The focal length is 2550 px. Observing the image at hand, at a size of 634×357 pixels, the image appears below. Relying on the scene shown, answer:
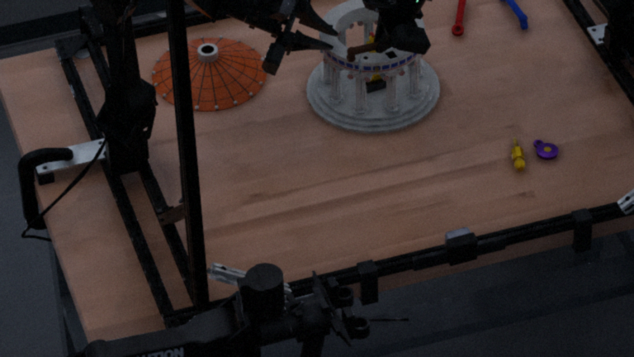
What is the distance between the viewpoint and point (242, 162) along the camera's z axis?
4.379 m

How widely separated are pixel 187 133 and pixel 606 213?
78.4 cm

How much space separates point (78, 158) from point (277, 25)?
411 millimetres

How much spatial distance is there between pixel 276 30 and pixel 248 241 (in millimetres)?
376

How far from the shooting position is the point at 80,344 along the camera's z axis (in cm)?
476.7

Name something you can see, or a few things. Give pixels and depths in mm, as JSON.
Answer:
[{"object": "blue rafter", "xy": [518, 11], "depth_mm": 4629}, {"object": "red rafter", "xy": [460, 12], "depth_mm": 4635}, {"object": "brown rafter", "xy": [356, 49], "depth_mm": 4323}, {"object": "column", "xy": [390, 103], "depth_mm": 4427}, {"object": "shield", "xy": [550, 153], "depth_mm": 4358}]

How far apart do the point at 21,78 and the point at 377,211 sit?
2.413ft

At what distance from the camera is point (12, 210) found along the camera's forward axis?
218.42 inches

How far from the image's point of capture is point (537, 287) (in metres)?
4.888

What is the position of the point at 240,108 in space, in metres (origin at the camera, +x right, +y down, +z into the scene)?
(-0.134, -0.123, 4.486)

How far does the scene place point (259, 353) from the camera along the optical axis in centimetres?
380.7

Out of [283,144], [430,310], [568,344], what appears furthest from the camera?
[568,344]

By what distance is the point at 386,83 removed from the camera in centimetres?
440.4

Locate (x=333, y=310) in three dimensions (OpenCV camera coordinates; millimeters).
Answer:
(24, 197, 3814)

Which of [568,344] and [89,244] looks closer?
[89,244]

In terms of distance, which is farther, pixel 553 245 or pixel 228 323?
pixel 553 245

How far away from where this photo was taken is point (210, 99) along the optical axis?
4.489 m

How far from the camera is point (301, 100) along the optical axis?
14.758 ft
